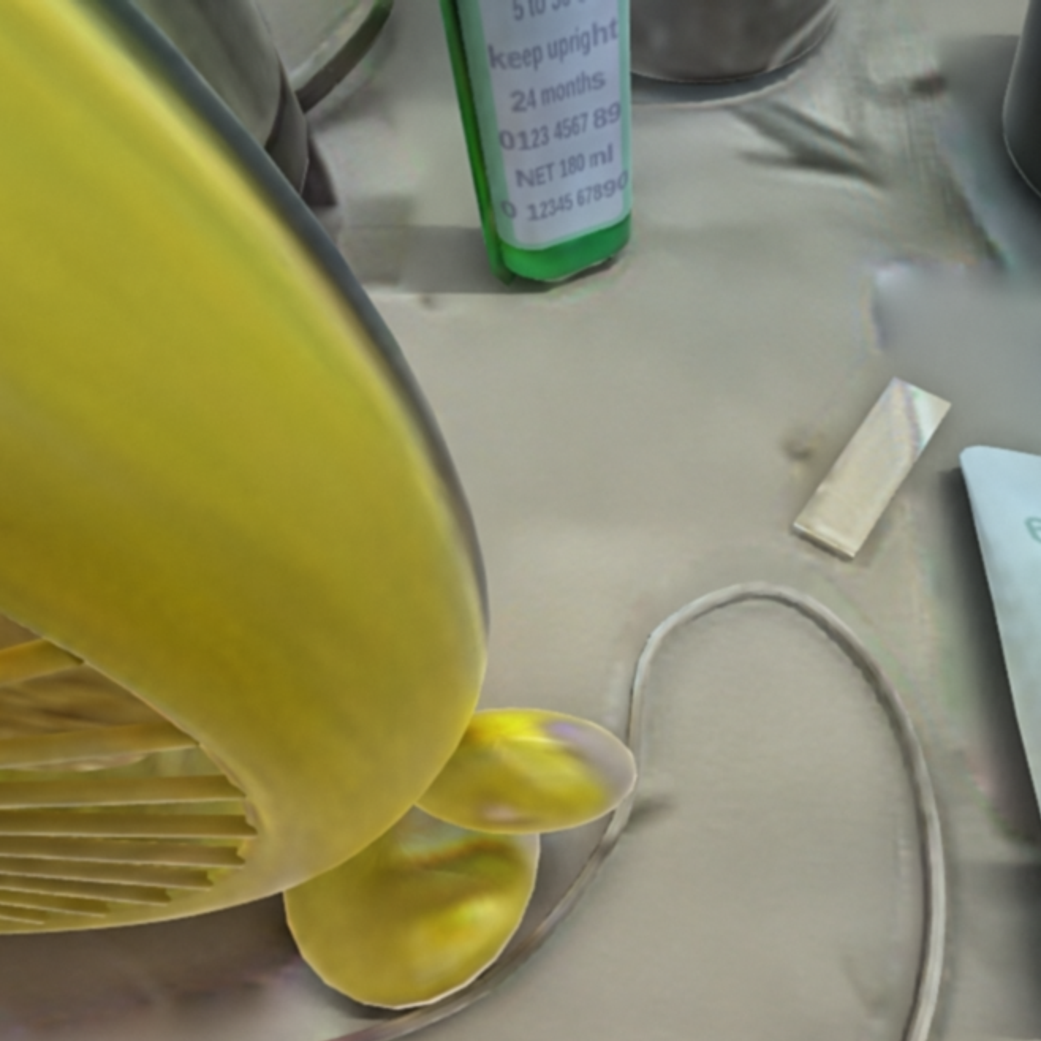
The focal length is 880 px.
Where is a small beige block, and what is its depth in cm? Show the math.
Location: (875, 456)
Endpoints: (844, 448), (899, 485)
Size in the image = √((899 − 844)² + (485 − 448)²) = 66 px
Real size ≈ 1.7 cm
Depth = focal length × real size ÷ size in the image = 880 × 1.7 ÷ 66 = 22.7 cm
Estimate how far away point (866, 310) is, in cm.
25.2
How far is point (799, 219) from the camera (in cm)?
26.9
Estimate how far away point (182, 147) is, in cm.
5.2
